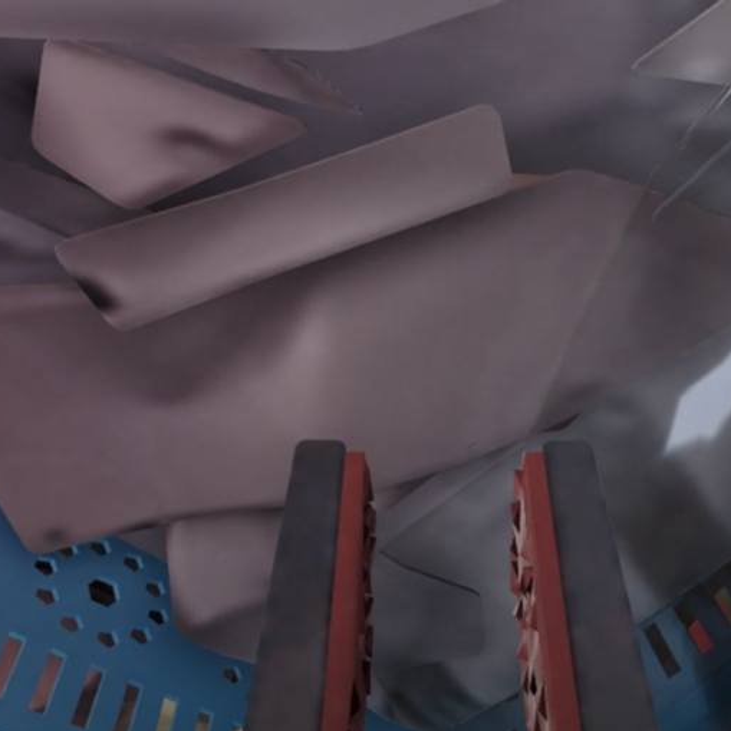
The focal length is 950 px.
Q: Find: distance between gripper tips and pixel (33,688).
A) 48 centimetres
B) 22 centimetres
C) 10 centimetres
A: C)
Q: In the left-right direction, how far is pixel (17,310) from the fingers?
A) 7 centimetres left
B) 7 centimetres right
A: A)
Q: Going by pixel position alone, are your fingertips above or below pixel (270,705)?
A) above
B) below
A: A)
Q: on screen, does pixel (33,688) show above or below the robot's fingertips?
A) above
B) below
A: B)
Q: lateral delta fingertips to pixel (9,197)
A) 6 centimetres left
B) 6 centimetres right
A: A)
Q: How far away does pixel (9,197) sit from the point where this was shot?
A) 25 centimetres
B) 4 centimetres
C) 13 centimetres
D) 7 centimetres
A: C)
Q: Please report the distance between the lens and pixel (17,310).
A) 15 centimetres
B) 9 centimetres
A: A)
